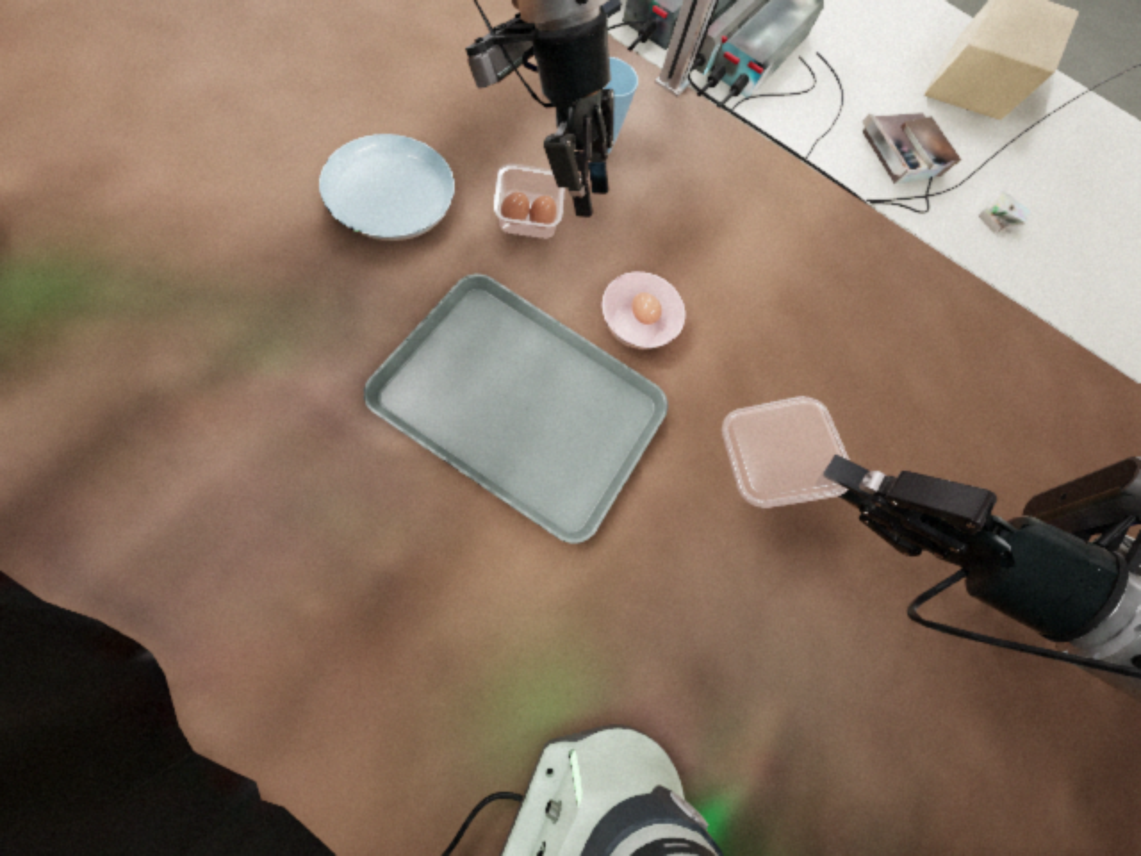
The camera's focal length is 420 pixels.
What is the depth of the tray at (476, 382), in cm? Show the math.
Real size ≈ 34.9 cm
Opposite edges: (413, 330), (629, 476)
Size in pixels = √((629 − 413)² + (476 − 330)²) = 261 px
Depth = focal length × real size ÷ size in pixels = 420 × 34.9 ÷ 261 = 56.2 cm
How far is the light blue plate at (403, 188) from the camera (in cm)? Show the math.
Real size ≈ 18.1 cm
Opposite edges: (330, 157), (443, 214)
Size in pixels = √((443 − 330)² + (214 − 157)²) = 127 px
Depth = focal length × real size ÷ size in pixels = 420 × 18.1 ÷ 127 = 59.9 cm
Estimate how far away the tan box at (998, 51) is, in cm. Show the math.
Real size ≈ 20.3 cm
Opposite edges: (963, 30), (1044, 80)
Size in pixels = √((1044 − 963)² + (80 − 30)²) = 95 px
Depth = focal length × real size ÷ size in pixels = 420 × 20.3 ÷ 95 = 89.7 cm
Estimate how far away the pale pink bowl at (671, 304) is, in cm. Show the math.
Real size ≈ 11.7 cm
Opposite edges: (602, 311), (684, 311)
Size in pixels = 684 − 602 = 82 px
Depth = focal length × real size ÷ size in pixels = 420 × 11.7 ÷ 82 = 59.9 cm
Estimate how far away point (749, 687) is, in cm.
51.3
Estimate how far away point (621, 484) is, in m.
0.543
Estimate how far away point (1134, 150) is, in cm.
94.5
